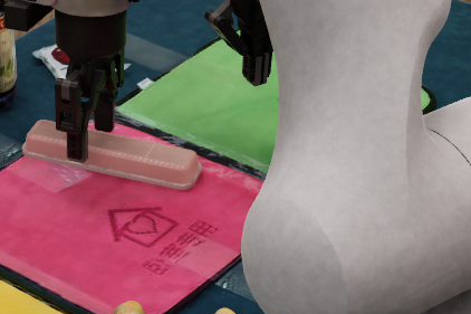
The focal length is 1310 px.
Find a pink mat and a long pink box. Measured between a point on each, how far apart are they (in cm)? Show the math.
Pink mat: at (40, 234), depth ~ 135.6 cm
Long pink box: at (184, 165), depth ~ 141.5 cm
Difference across the image ~ 16.7 cm
Depth difference = 141.5 - 135.6 = 5.9 cm
Straight-line distance = sqrt(difference across the image**2 + depth difference**2) = sqrt(16.7**2 + 5.9**2) = 17.7 cm
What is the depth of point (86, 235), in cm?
135.6
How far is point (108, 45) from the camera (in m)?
1.35
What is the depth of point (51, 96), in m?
1.58
